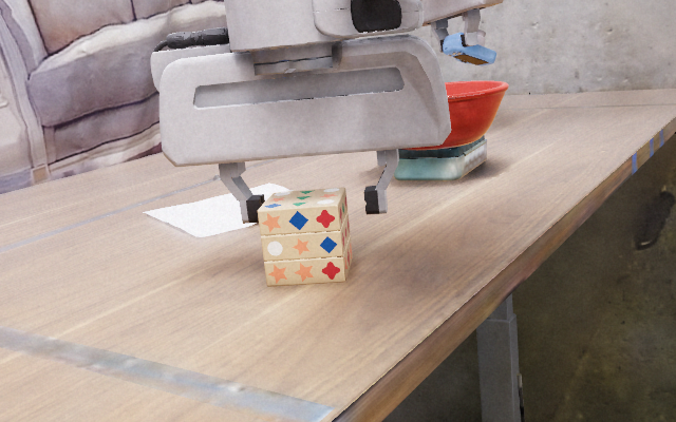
The white sheet at pixel (196,213) lies at roughly 759 millimetres from the camera.
The scene depth at the cube at pixel (317,253) is 513 millimetres.
From the viewpoint of this photo, the spot at (176,378) is 396 millimetres away.
